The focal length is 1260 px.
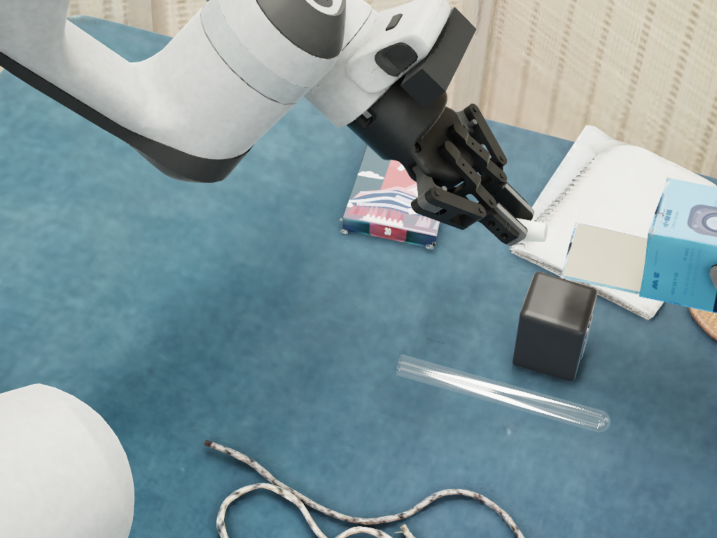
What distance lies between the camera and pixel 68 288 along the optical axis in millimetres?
1202

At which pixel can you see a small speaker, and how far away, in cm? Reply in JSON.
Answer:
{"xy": [556, 345], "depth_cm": 111.7}

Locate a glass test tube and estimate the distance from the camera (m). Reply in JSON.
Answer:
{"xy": [422, 371], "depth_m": 1.124}

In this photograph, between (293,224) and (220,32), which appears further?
(293,224)

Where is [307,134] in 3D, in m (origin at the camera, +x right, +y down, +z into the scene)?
(-0.056, -0.148, 1.390)

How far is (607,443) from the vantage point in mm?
1097

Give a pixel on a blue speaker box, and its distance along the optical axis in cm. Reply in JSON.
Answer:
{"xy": [678, 242], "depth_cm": 99.0}

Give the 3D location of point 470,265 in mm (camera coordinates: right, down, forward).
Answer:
(111, -4, 1252)

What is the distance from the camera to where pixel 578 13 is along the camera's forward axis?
1.66m

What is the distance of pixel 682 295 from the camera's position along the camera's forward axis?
3.354 feet

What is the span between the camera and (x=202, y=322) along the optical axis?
117.8 cm

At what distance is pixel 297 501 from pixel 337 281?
0.889 feet

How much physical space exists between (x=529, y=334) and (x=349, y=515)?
0.760 feet

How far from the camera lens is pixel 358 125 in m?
1.00

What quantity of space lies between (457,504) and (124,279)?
1.300 feet

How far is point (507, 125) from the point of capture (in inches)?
55.78

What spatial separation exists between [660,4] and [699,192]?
0.57 metres

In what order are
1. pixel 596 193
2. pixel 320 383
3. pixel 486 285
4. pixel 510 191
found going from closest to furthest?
pixel 510 191, pixel 320 383, pixel 486 285, pixel 596 193

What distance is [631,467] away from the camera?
1.08 metres

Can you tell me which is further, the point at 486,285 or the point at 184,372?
the point at 486,285
